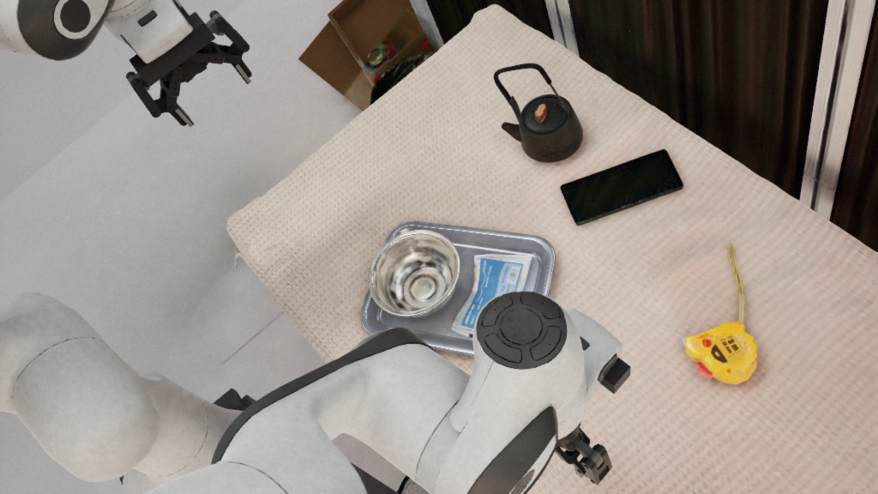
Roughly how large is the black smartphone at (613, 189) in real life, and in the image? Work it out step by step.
Actual size ≈ 16.0 cm
Opposite edges: (567, 206), (675, 168)
Size in the image = sqrt((675 - 567)^2 + (206 - 168)^2) = 114 px
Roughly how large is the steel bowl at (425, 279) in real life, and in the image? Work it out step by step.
Actual size ≈ 13.4 cm
Opposite edges: (368, 273), (459, 273)
Size in the image = 459 - 368 = 91 px
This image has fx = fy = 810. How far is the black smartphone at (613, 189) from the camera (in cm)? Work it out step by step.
Depth = focal length * actual size / size in the image = 810 * 16.0 / 114 = 113.7 cm
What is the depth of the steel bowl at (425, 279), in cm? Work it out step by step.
Depth = focal length * actual size / size in the image = 810 * 13.4 / 91 = 119.3 cm
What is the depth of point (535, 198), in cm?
119.8
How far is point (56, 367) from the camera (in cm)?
80.0
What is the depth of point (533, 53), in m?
1.332
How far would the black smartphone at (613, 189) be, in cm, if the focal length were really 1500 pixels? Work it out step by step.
Depth = focal length * actual size / size in the image = 1500 * 16.0 / 114 = 210.5 cm
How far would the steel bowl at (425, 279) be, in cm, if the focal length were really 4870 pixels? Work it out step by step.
Depth = focal length * actual size / size in the image = 4870 * 13.4 / 91 = 717.1 cm
